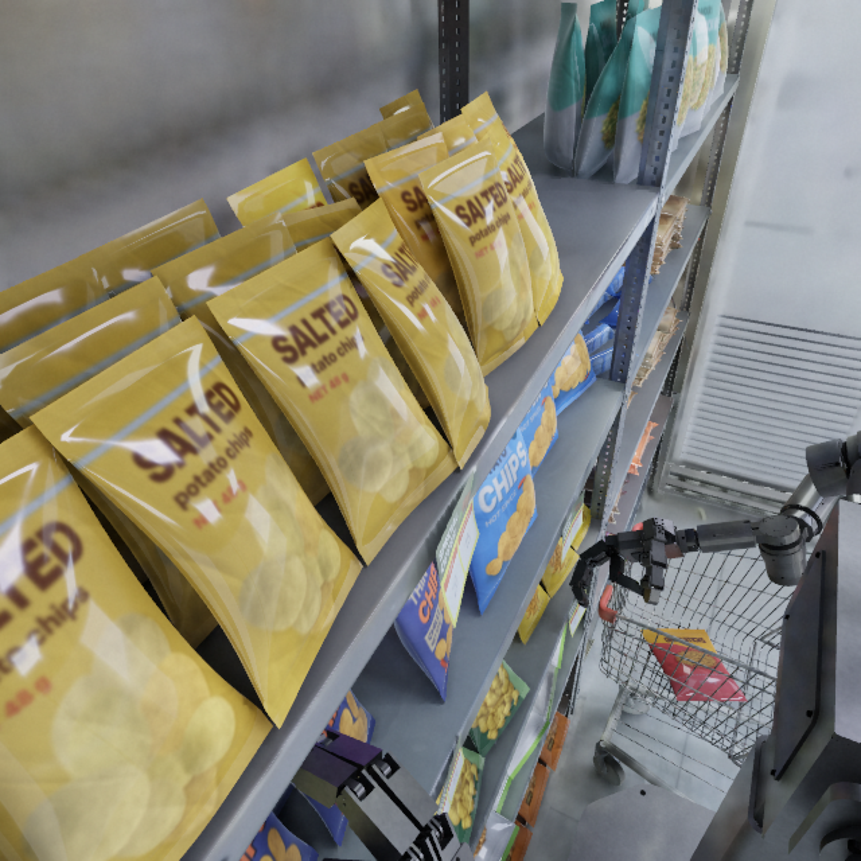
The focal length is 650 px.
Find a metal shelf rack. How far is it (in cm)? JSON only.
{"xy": [667, 98], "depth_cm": 97.0}
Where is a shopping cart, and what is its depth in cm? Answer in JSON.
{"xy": [630, 698], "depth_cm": 196.7}
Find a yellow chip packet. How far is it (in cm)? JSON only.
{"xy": [328, 392], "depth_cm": 41.3}
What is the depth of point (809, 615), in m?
0.731
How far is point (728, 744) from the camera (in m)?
1.939
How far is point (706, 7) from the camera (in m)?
1.194
